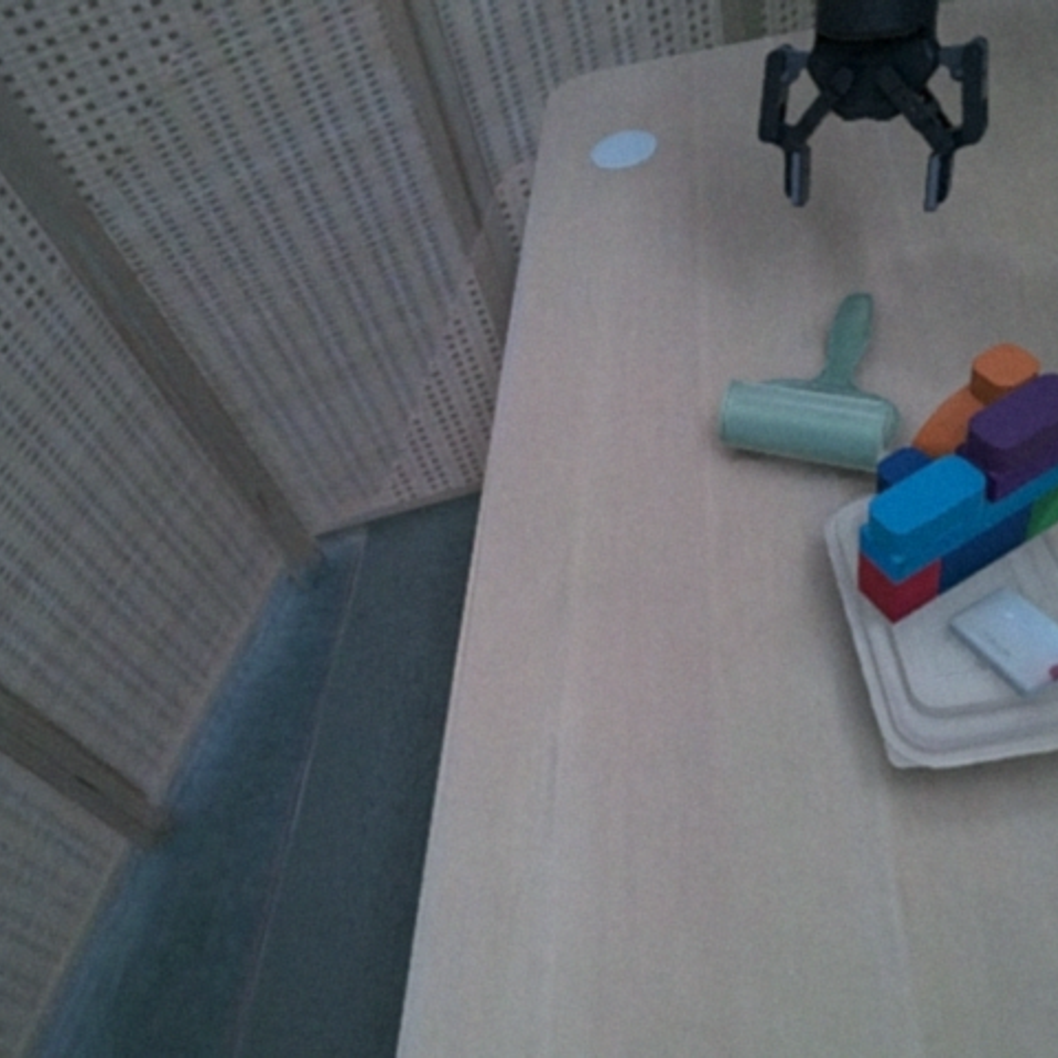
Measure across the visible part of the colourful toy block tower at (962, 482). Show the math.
Physical span ≈ 8.9 cm
Opposite edges: (914, 437), (1026, 542)
Span in pixels = sqrt((1026 - 914)^2 + (542 - 437)^2) = 154 px
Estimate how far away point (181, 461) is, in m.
1.439
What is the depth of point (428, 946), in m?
0.542
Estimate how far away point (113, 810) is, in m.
1.414
